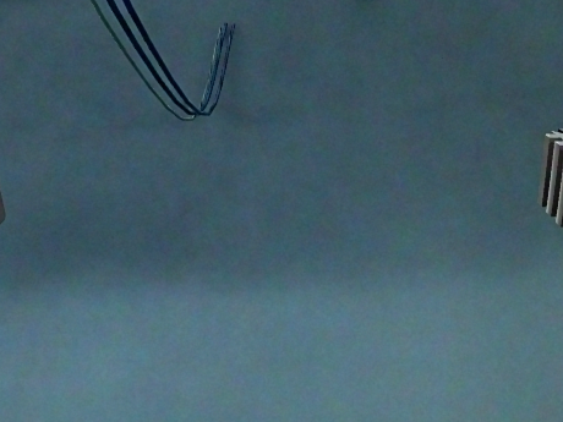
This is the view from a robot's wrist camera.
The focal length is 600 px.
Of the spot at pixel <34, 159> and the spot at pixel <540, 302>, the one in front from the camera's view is the spot at pixel <540, 302>.
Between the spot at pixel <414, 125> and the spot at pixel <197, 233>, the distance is 32.6 cm.
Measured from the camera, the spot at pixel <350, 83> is 83.9 cm away.
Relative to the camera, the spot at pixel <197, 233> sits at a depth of 75.2 cm.
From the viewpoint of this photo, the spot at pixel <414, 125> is 80.7 cm away.
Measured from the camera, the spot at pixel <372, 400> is 65.9 cm away.
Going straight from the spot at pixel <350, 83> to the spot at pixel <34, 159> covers 46.1 cm.
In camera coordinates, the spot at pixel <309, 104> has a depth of 82.6 cm.
